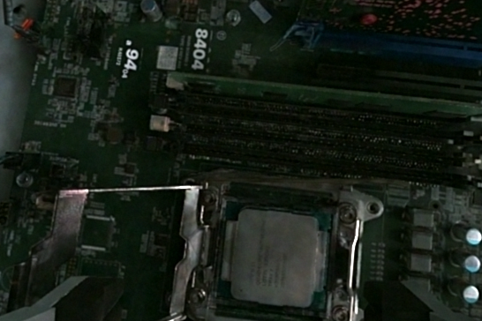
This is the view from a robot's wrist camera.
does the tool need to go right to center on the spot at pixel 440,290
Yes
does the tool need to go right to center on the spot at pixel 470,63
Yes
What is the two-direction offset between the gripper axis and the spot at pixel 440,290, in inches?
Right 3.8 inches and down 0.9 inches
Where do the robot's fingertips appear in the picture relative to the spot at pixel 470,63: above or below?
Below
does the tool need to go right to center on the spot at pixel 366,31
Yes
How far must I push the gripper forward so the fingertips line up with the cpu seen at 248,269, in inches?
About 1.6 inches
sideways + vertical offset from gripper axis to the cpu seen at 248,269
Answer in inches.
Right 0.1 inches and down 0.4 inches
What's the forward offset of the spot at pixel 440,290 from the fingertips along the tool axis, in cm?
About 4.6 centimeters
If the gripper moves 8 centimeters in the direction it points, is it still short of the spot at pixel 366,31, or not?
No
